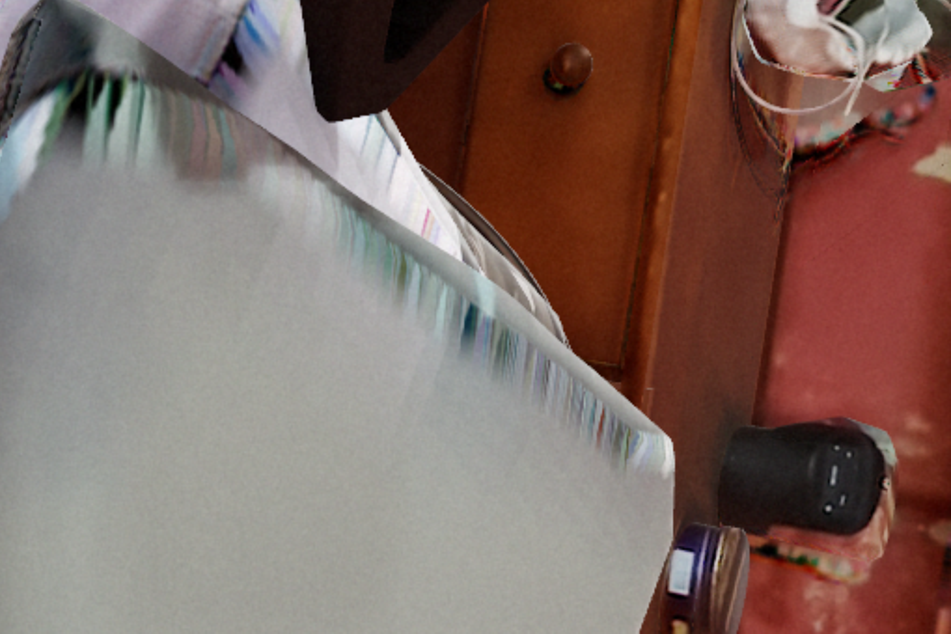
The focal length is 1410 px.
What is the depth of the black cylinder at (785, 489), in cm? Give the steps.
Real size: about 16.3 cm
Endpoints: (719, 478), (894, 508)
Size in pixels = sqrt((894 - 719)^2 + (508 - 478)^2) = 178 px
Distance = focal length * real size / size in pixels = 1410 * 16.3 / 178 = 129.1 cm
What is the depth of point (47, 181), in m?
0.182
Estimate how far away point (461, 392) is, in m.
0.265
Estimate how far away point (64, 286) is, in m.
0.182
